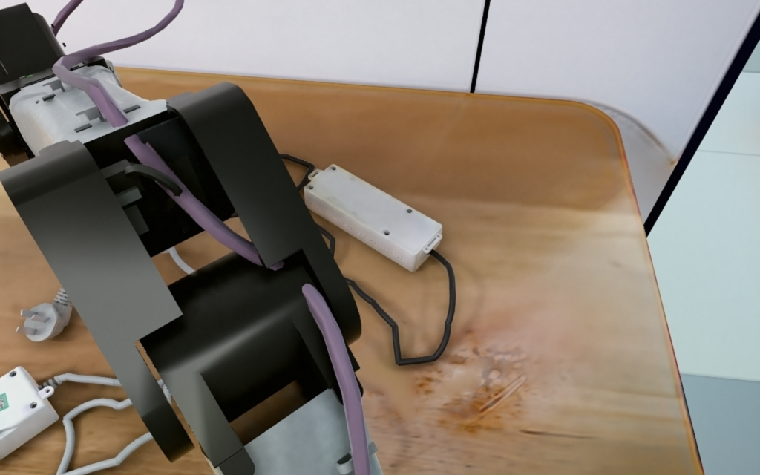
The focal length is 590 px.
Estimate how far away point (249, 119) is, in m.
0.231
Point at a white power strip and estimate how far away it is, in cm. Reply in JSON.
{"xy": [399, 228], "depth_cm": 62.9}
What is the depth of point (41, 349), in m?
0.565
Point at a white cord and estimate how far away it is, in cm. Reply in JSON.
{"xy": [119, 406], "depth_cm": 51.3}
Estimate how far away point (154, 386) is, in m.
0.209
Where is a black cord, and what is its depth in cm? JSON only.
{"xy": [395, 342], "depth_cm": 55.9}
